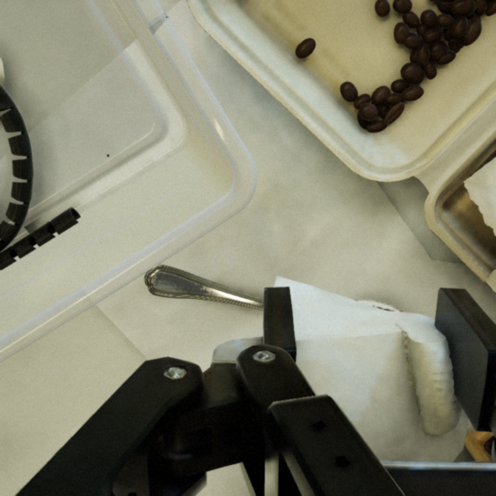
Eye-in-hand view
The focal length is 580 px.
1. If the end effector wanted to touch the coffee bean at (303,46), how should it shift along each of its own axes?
0.5 cm left; 7.2 cm up; 17.4 cm forward
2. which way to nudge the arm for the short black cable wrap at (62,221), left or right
Left
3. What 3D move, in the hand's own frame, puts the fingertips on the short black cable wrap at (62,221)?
13.7 cm left; 2.0 cm down; 15.6 cm forward
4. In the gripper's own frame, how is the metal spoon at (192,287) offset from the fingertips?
6.7 cm left; 6.4 cm down; 16.7 cm forward
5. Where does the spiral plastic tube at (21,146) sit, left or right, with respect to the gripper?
Left
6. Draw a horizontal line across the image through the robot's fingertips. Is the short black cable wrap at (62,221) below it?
No
